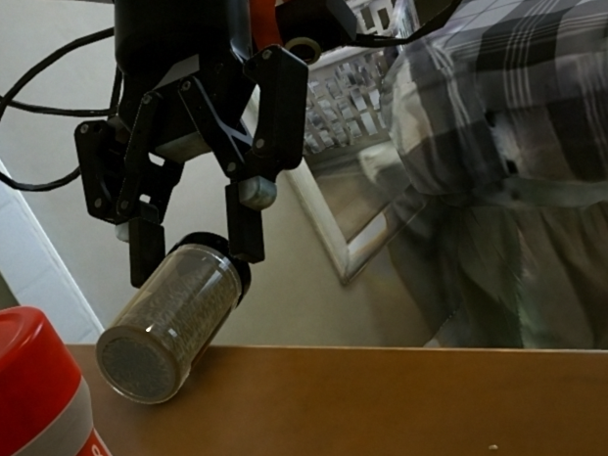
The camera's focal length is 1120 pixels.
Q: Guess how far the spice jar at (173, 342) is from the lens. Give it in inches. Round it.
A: That's 20 inches.
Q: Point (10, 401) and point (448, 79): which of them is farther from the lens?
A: I'd go with point (448, 79).
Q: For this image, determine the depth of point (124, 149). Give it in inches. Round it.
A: Roughly 25 inches.
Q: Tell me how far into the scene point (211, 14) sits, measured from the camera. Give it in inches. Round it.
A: Depth: 23 inches.
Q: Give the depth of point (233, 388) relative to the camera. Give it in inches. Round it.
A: Maybe 20 inches.
